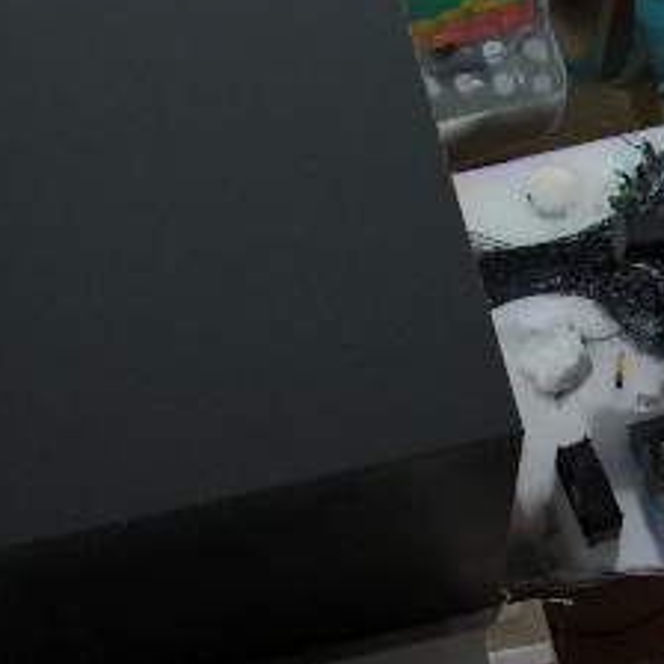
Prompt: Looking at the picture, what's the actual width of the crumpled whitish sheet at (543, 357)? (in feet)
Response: Approx. 0.3 ft.

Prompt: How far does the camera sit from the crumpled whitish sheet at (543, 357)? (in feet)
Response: Approx. 10.8 ft.

